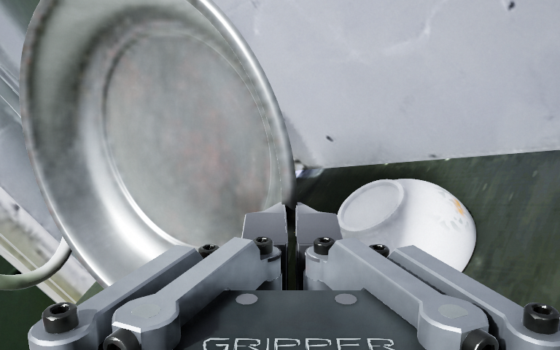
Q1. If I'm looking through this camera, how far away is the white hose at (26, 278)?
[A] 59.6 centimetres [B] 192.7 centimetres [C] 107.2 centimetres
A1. A

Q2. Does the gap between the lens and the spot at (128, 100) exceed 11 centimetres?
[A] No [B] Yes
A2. B

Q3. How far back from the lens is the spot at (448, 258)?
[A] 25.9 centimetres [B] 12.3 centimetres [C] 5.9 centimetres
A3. A

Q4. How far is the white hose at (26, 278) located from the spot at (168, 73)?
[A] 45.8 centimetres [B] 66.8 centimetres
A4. A

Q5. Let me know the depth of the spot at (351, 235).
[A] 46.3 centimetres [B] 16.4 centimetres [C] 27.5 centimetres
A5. C

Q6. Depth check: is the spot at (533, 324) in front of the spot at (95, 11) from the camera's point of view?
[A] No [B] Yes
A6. B

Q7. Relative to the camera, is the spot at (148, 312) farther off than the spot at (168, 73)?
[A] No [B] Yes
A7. A

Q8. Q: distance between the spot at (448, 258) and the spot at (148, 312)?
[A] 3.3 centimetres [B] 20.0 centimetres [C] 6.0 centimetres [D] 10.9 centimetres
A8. B

